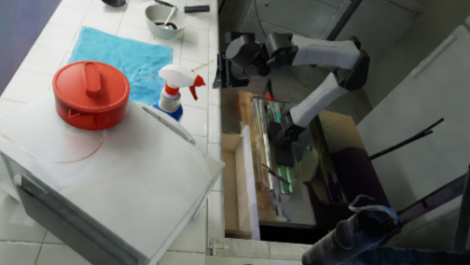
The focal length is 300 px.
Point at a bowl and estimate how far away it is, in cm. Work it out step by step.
Position in the image: (155, 15)
Endpoints: (144, 12), (181, 31)
Span in pixels = √((181 - 144)² + (31 - 12)²) = 42 px
True span ≈ 14.3 cm
Distance from the camera = focal length × true span / span in pixels = 300 × 14.3 / 42 = 102.1 cm
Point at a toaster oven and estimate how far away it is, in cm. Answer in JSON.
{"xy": [100, 215], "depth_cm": 44.8}
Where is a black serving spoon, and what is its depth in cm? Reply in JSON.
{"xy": [116, 2], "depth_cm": 110.3}
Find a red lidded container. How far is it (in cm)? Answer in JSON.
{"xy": [98, 90], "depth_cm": 49.8}
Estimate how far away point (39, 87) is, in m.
0.774
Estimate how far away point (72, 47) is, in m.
0.899
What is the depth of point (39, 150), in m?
0.474
